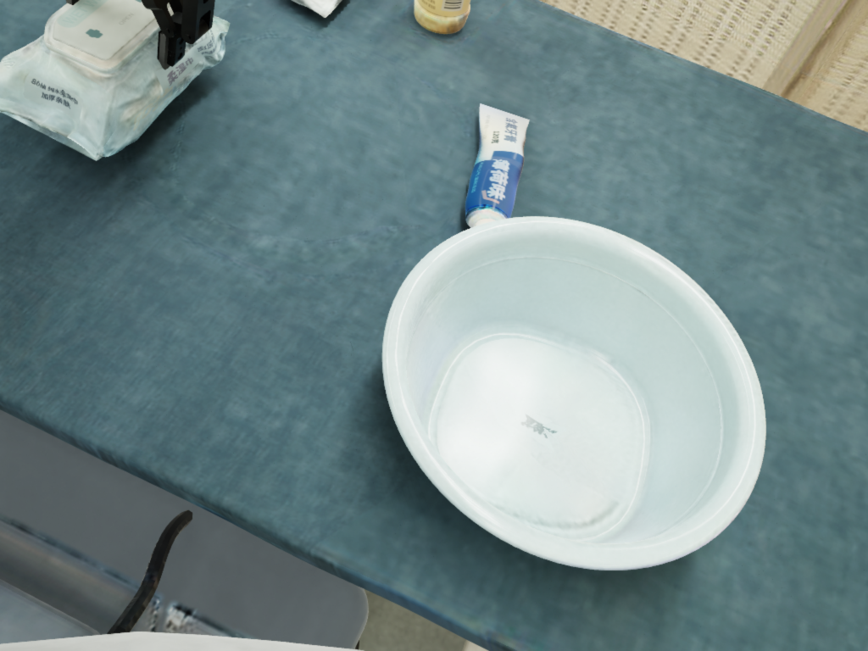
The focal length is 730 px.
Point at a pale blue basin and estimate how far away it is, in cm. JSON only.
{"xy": [532, 405], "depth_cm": 56.2}
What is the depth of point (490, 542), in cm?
50.2
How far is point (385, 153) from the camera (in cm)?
69.3
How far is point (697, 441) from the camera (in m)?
0.524
